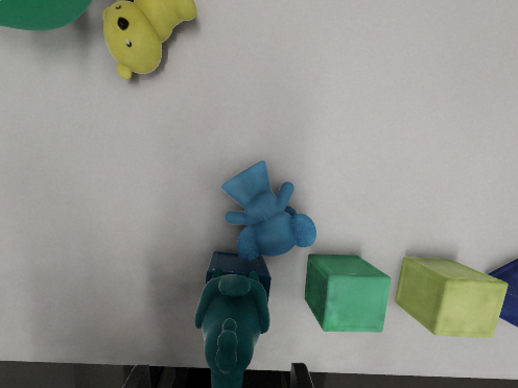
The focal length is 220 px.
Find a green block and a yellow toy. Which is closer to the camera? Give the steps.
Green block: at (365, 289), depth ≈ 19.2 cm
Yellow toy: at (159, 7), depth ≈ 17.0 cm
Compare the depths: 17.0 < 19.2
Answer: yellow toy
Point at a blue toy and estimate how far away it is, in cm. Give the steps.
Location: (278, 233)
Edges: (249, 168), (282, 254)
Size in the image = √((282 - 249)² + (254 - 168)²) = 92 px
Physical size ≈ 8.2 cm
Distance from the camera = focal length × physical size / size in the image = 220 × 8.2 / 92 = 19.6 cm
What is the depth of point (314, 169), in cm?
22.5
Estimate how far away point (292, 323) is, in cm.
25.6
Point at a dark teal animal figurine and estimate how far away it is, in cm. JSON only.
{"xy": [227, 320], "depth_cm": 13.3}
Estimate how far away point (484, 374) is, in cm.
27.4
